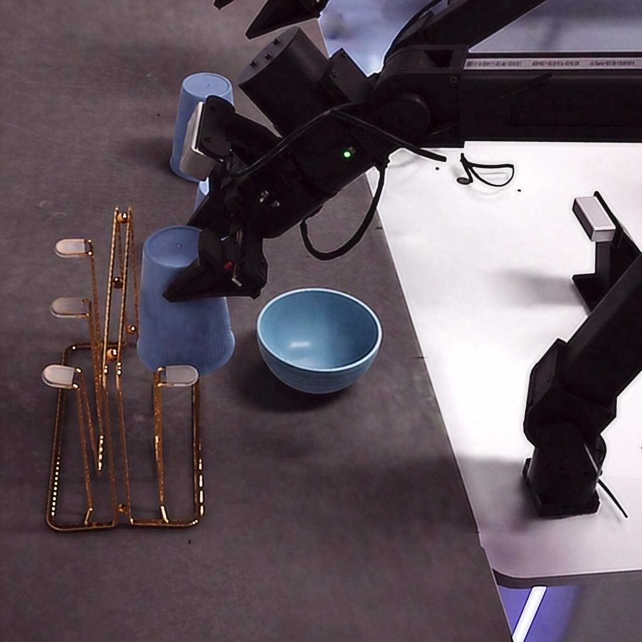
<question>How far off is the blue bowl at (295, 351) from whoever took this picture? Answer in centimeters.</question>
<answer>116.7 cm.</answer>
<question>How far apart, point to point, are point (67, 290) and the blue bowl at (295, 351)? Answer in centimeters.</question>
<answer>25.2 cm.</answer>
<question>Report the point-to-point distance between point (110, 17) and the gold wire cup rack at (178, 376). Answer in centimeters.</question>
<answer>91.2 cm.</answer>
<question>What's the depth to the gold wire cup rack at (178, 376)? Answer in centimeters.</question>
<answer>92.8 cm.</answer>
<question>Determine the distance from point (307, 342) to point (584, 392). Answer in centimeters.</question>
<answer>32.3 cm.</answer>
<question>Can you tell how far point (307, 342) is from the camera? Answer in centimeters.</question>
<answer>117.4 cm.</answer>
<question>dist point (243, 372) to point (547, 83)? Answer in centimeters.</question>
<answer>47.5 cm.</answer>
